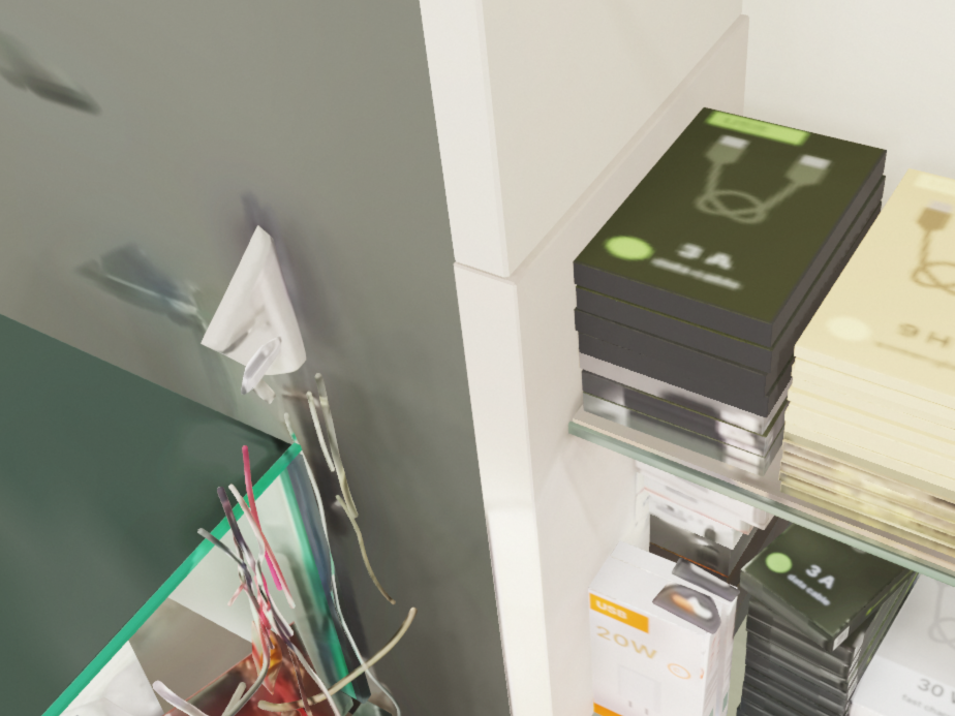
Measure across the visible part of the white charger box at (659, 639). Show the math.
Physical span: about 9.3 cm
Endpoints: (590, 639), (720, 639)
Span in pixels = 720 - 590 = 130 px
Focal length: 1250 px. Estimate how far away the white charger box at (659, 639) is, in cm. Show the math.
Distance from the camera = focal length * physical span / span in pixels = 1250 * 9.3 / 130 = 89.4 cm
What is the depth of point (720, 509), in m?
0.825
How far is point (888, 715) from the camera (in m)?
0.832
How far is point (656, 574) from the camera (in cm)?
85.1
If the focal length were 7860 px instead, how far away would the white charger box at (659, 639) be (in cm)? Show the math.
Distance from the camera = focal length * physical span / span in pixels = 7860 * 9.3 / 130 = 562.3 cm
